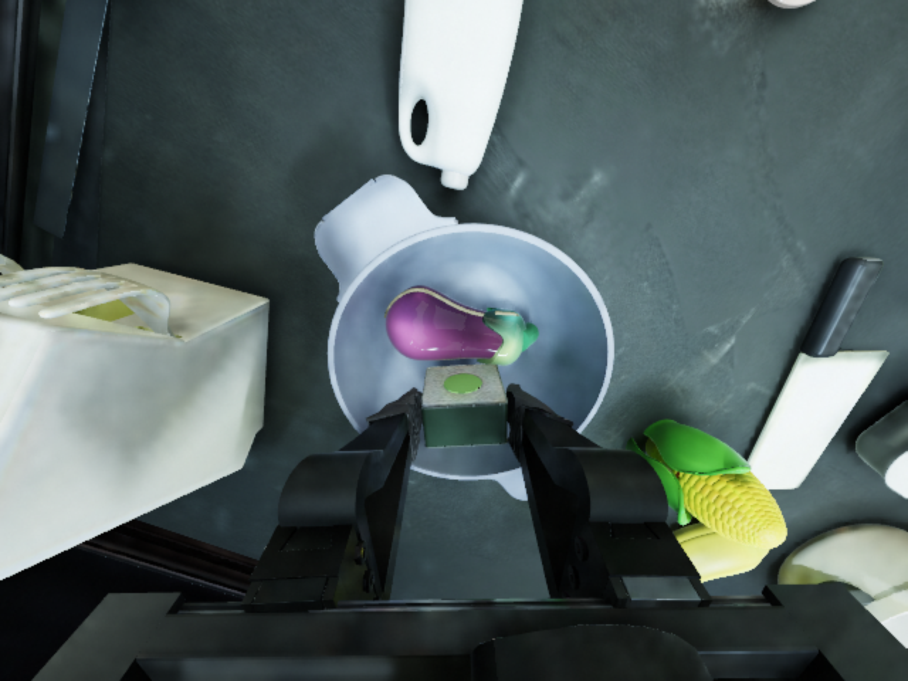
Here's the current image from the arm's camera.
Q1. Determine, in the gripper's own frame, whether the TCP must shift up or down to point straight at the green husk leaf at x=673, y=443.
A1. down

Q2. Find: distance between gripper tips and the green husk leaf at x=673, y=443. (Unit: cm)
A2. 13.2 cm

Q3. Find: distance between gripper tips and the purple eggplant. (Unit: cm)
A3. 3.5 cm

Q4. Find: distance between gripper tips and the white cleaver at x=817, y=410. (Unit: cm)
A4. 23.8 cm

